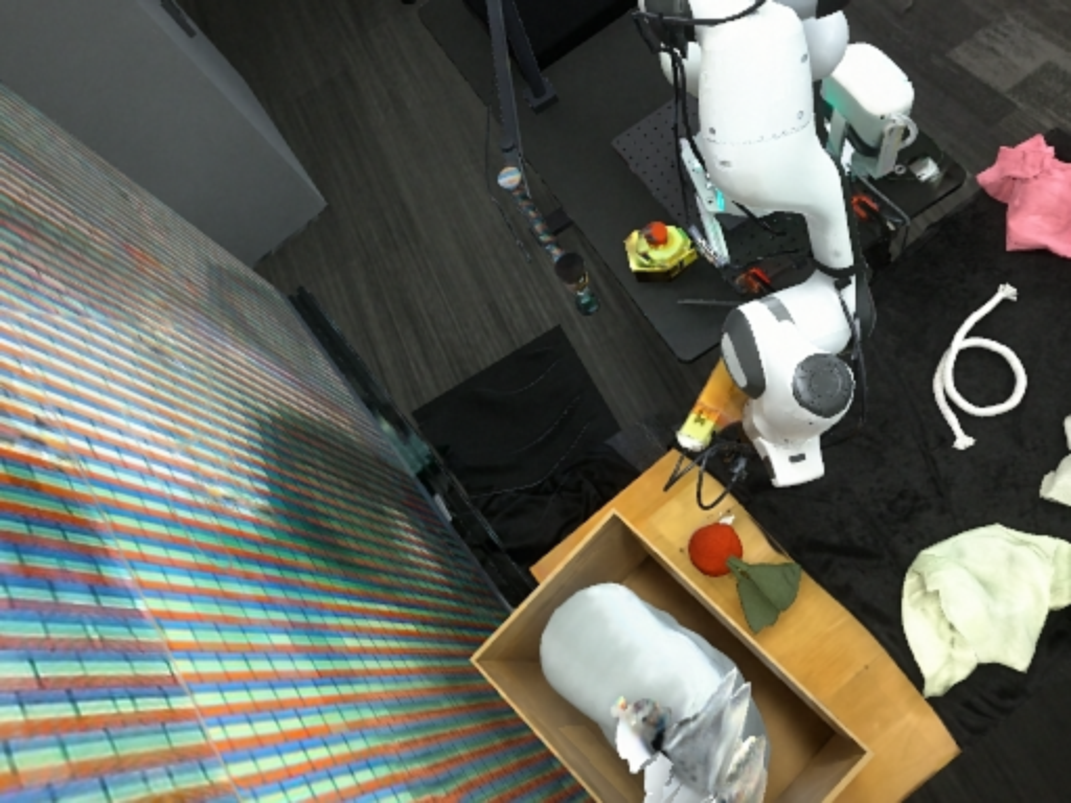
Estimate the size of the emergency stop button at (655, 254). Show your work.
Real size ≈ 11.7 cm
Endpoints: (631, 267), (690, 238)
Apparent size = √((690 − 631)² + (267 − 238)²) = 66 px
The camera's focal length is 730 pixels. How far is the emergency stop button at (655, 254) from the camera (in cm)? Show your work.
Distance from the camera = focal length × real size ÷ apparent size = 730 × 11.7 ÷ 66 = 129.4 cm
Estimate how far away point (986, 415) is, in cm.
115.3
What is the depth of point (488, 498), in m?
2.28
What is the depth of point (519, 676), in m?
1.04
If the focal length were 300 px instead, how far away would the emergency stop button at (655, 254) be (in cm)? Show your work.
Distance from the camera = focal length × real size ÷ apparent size = 300 × 11.7 ÷ 66 = 53.2 cm
